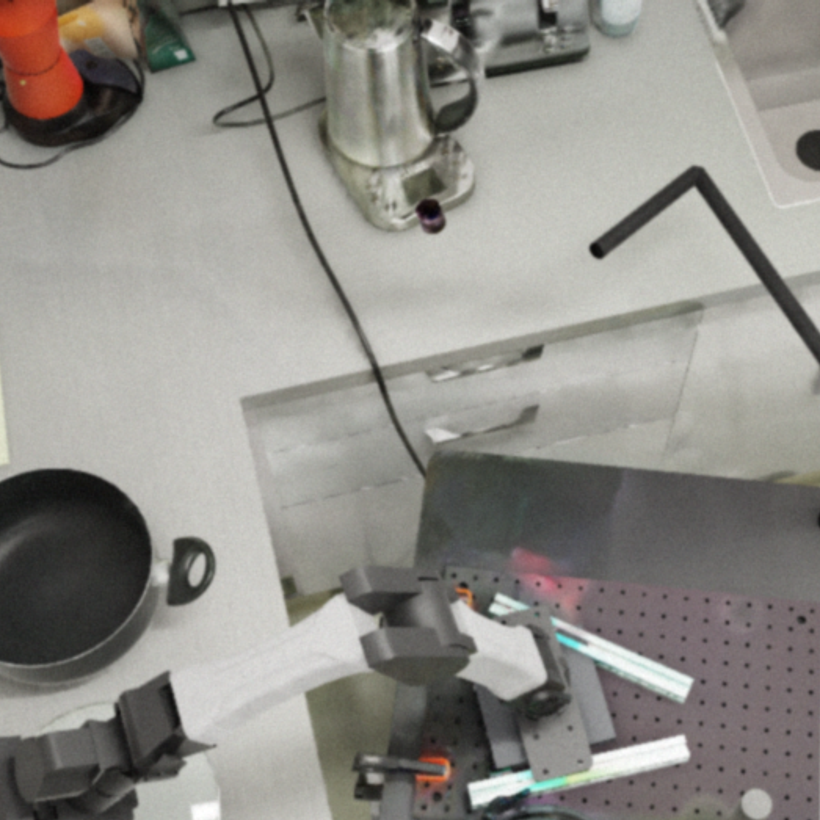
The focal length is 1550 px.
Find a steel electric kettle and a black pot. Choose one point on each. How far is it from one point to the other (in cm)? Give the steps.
Steel electric kettle: at (378, 126), depth ≈ 202.9 cm
Black pot: at (54, 574), depth ≈ 185.2 cm
Gap across the image ≈ 68.0 cm
Depth gap = 202.9 - 185.2 = 17.7 cm
Straight-line distance = √(gap across the image² + depth gap²) = √(68.0² + 17.7²) = 70.3 cm
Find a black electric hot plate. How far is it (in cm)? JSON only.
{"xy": [119, 90], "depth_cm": 213.8}
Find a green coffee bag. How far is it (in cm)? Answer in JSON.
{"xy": [156, 14], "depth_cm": 208.7}
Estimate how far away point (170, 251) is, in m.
2.061
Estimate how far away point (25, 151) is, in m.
2.116
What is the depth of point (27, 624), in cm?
182.4
